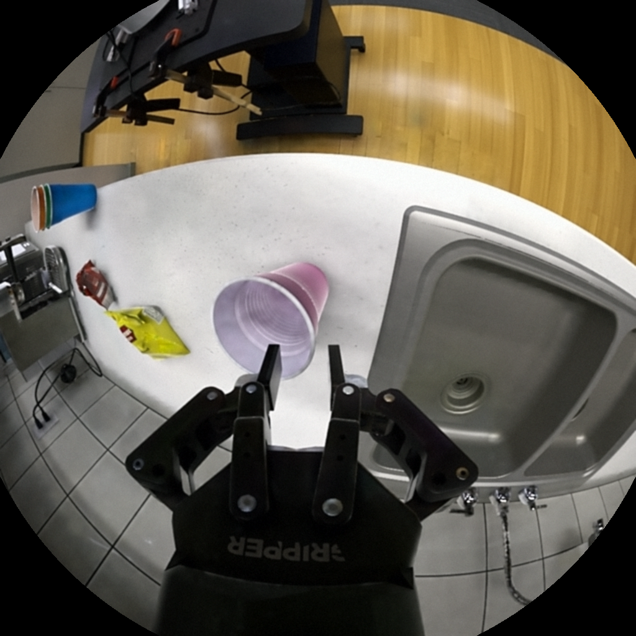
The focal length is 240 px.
Q1. Work out how far the spot at x=451, y=225 is from the camera's viewpoint. No need to be exact. Write numbers in words.
A1. Twenty-one centimetres

Q2. The silver espresso machine at x=43, y=317 vs the purple plastic cup at x=292, y=297: is the first one farther from the camera? Write 1 for yes and 0 for no.
A2. 1

Q3. What's the range from the camera to the faucet spout at x=505, y=521? No need to be exact. Write numbers in words.
A3. Twenty-nine centimetres

Q4. From the camera's point of view, is the blue plastic cup at x=67, y=208 more than 20 centimetres away? Write 1 for yes and 0 for no.
A4. 1

Q5. Does the camera see the spot at x=152, y=445 at a greater distance than the drip tray at x=62, y=277? Write 1 for yes and 0 for no.
A5. 0

Q6. Where along the depth axis is the red snack bag at x=94, y=280, counting from the camera? No need to be exact. Write numbers in words.
A6. Thirty-seven centimetres

Q7. How much is the distance from the red snack bag at x=94, y=280 to the drip tray at x=62, y=277? No need to be exact. Write numbers in words.
A7. Thirty-one centimetres

Q8. Under 3.5 centimetres from the camera, the spot at x=442, y=437? Write 1 for yes and 0 for no.
A8. 0

